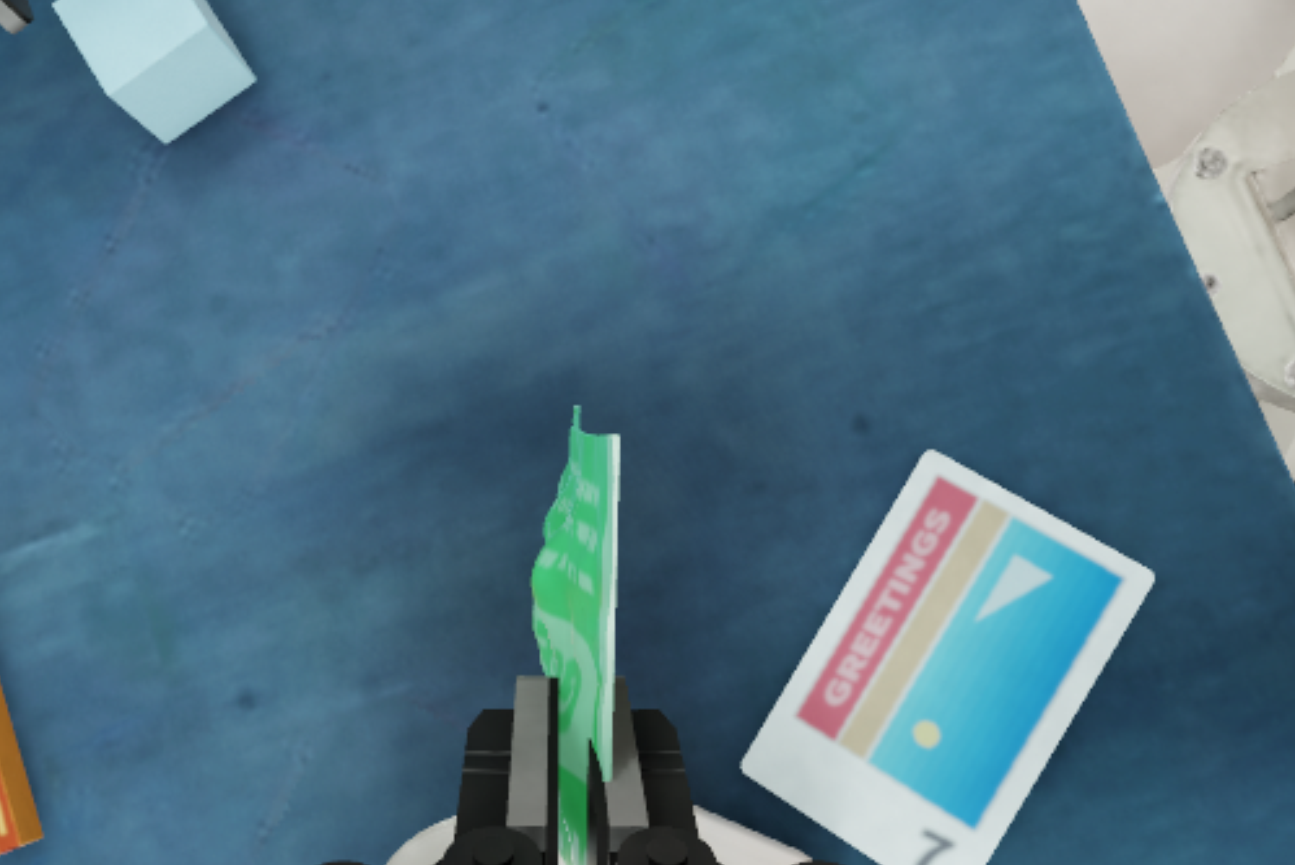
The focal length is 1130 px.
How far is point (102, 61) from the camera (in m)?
0.456
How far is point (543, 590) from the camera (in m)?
0.177
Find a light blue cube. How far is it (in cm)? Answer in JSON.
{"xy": [144, 22], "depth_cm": 45.5}
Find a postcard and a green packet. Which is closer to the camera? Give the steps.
Postcard: pixel (974, 645), depth ~ 41.8 cm
Green packet: pixel (585, 489), depth ~ 17.1 cm
Comparison: 17.1 < 41.8
Closer: green packet
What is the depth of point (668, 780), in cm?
15.8
